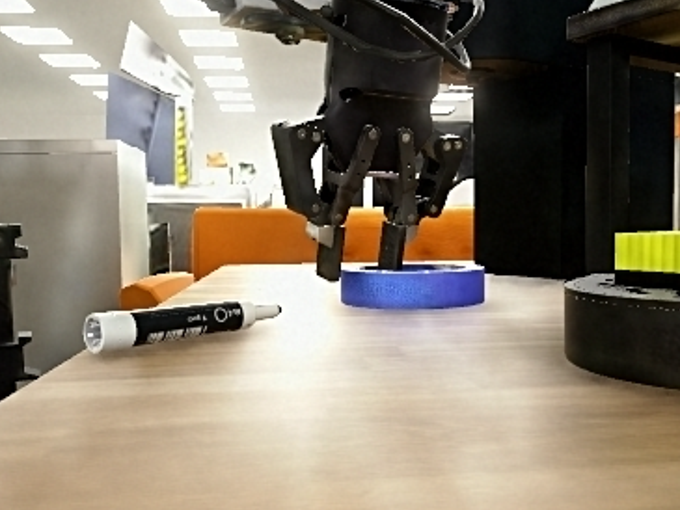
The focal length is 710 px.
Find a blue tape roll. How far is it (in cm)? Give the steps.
Pixel: (394, 293)
Opposite edges: (341, 285), (483, 285)
Size in pixels = 483 - 341 = 142 px
Physical size ≈ 9.9 cm
Distance from the camera = focal length * physical size / size in pixels = 710 * 9.9 / 142 = 49.5 cm
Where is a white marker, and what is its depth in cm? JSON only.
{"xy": [176, 328], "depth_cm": 34.6}
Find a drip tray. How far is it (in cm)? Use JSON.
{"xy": [608, 328], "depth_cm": 25.4}
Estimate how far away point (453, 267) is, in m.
0.534
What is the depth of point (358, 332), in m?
0.379
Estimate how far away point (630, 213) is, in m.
0.706
